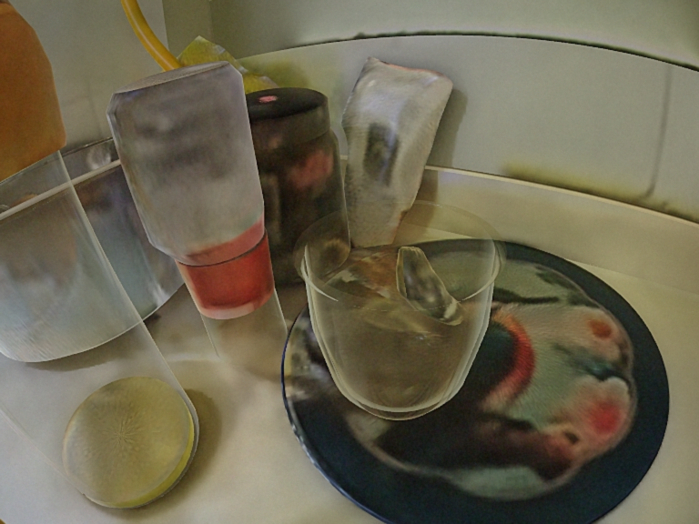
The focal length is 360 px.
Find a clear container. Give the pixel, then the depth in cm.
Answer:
(410,257), 16.0 cm

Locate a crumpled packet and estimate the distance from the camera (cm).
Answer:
[384, 166], 25.0 cm

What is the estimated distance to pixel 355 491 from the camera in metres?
0.115

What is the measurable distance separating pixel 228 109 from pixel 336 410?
13.2cm

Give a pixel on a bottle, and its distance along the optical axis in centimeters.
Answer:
(204, 198), 12.9 centimeters

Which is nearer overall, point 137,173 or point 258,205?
point 137,173

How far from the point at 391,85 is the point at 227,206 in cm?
16.9

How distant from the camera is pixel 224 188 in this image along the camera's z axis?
0.133m

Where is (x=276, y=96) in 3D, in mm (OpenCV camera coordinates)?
(-46, -104, 206)

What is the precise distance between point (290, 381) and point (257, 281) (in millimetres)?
50

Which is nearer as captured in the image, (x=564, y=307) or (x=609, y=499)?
(x=609, y=499)

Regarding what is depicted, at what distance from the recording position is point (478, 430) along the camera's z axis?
0.131 metres

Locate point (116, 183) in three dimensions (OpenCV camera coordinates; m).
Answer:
(-0.116, -0.039, 0.152)

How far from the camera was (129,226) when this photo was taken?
0.167m

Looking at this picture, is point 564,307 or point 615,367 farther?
point 564,307

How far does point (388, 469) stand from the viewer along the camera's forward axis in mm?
122

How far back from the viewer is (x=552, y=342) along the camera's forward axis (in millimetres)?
166

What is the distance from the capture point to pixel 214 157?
0.125 m

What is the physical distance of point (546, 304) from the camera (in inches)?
7.53

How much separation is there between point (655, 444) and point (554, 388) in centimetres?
5.9
